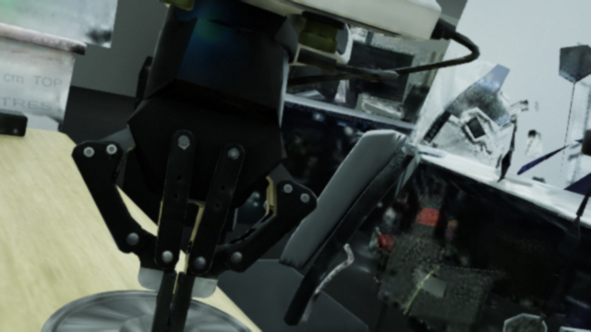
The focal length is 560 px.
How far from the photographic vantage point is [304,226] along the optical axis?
136.9 cm

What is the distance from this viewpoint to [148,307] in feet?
1.047

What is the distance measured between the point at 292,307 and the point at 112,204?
2.847 ft

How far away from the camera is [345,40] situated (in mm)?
354

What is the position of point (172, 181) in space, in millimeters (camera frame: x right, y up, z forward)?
(-61, -8, 276)

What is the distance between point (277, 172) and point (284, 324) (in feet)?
3.612

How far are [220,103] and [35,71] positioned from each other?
3.573ft

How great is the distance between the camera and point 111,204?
27.2 centimetres

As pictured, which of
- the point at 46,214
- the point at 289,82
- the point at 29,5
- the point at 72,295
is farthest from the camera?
the point at 29,5

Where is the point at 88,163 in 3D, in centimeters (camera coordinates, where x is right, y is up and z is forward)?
(-10.1, 0.1, 27.1)

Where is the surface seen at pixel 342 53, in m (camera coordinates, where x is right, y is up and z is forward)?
(0.029, 0.071, 0.351)

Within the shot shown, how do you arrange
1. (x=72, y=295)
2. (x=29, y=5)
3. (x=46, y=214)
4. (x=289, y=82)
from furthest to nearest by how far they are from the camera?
(x=29, y=5), (x=46, y=214), (x=72, y=295), (x=289, y=82)

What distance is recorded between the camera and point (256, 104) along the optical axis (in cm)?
28.7

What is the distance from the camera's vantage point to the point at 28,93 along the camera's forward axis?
1.226m

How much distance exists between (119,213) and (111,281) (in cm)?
32.1

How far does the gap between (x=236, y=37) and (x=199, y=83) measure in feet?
0.095

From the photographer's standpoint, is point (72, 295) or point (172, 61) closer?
point (172, 61)

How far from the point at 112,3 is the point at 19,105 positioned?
0.317 metres

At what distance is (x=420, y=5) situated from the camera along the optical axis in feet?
0.745

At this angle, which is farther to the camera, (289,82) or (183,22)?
(289,82)

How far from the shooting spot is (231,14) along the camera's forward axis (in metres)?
0.273

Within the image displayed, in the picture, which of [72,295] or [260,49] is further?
[72,295]

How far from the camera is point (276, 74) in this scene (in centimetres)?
28.6
